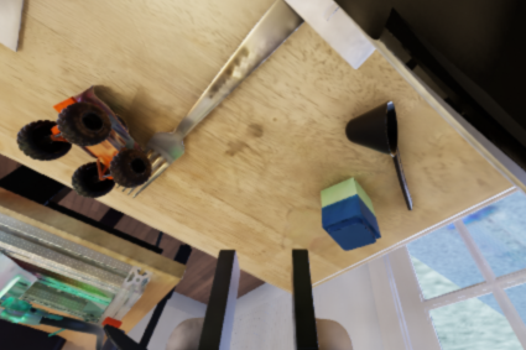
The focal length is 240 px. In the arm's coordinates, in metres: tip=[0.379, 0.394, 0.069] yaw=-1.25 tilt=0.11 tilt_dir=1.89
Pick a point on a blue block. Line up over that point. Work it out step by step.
Blue block: pixel (350, 219)
Where the gripper would land: (284, 144)
Gap right in the image: about 0.053 m
Gap up in the image: about -0.035 m
Image right, in the arm's axes = (cos(yaw), sin(yaw)) = (cos(-1.25), sin(-1.25)) = (0.315, -0.949)
Image up, in the arm's axes = (-sin(yaw), cos(yaw)) = (0.949, 0.315)
Move = gap right * image right + gap up * image up = 0.053 * (0.315, -0.949) + (-0.035) * (0.949, 0.315) = (-0.017, -0.061) m
Target = tip + move = (0.379, 0.394) + (-0.017, -0.061) = (0.362, 0.333) m
Distance to move = sqrt((-0.017)^2 + (-0.061)^2) = 0.063 m
Already lined up (within 0.02 m)? 0.063 >= 0.02, so no
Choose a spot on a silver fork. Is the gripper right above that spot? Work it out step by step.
Silver fork: pixel (244, 62)
Where the gripper would land: (284, 144)
Gap right in the image: about -0.025 m
Gap up in the image: about 0.065 m
Image right, in the arm's axes = (cos(yaw), sin(yaw)) = (cos(-1.25), sin(-1.25)) = (0.315, -0.949)
Image up, in the arm's axes = (-sin(yaw), cos(yaw)) = (0.949, 0.315)
Move = gap right * image right + gap up * image up = -0.025 * (0.315, -0.949) + 0.065 * (0.949, 0.315) = (0.054, 0.044) m
Target = tip + move = (0.379, 0.394) + (0.054, 0.044) = (0.433, 0.438) m
Distance to move = sqrt(0.054^2 + 0.044^2) = 0.070 m
Lined up (within 0.02 m)? 0.070 >= 0.02, so no
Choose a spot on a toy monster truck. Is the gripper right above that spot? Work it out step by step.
Toy monster truck: pixel (97, 140)
Where the gripper would land: (284, 144)
Gap right in the image: about -0.114 m
Gap up in the image: about 0.025 m
Image right, in the arm's axes = (cos(yaw), sin(yaw)) = (cos(-1.25), sin(-1.25)) = (0.315, -0.949)
Image up, in the arm's axes = (-sin(yaw), cos(yaw)) = (0.949, 0.315)
Move = gap right * image right + gap up * image up = -0.114 * (0.315, -0.949) + 0.025 * (0.949, 0.315) = (-0.012, 0.116) m
Target = tip + move = (0.379, 0.394) + (-0.012, 0.116) = (0.367, 0.510) m
Distance to move = sqrt((-0.012)^2 + 0.116^2) = 0.117 m
Lined up (within 0.02 m)? 0.117 >= 0.02, so no
